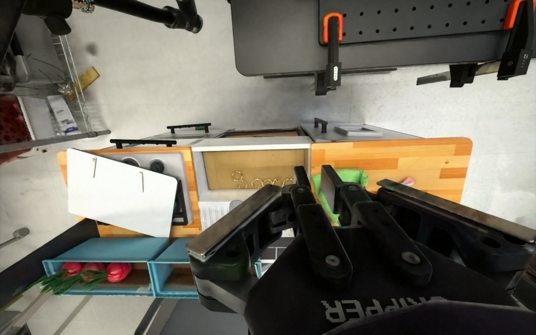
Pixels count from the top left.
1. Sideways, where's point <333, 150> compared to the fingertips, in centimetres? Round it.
Right by 13 cm
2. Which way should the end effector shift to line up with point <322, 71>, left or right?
Right
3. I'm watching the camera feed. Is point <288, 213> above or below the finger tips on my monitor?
Below
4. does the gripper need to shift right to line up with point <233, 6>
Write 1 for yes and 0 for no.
0
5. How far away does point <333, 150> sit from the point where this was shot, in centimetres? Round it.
55 cm
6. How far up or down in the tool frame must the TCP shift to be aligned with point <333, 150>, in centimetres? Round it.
Down by 10 cm
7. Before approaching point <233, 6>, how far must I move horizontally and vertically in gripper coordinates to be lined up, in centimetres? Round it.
Left by 9 cm / up by 18 cm
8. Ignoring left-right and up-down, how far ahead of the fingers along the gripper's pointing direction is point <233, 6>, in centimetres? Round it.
26 cm
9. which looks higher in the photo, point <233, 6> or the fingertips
Point <233, 6>
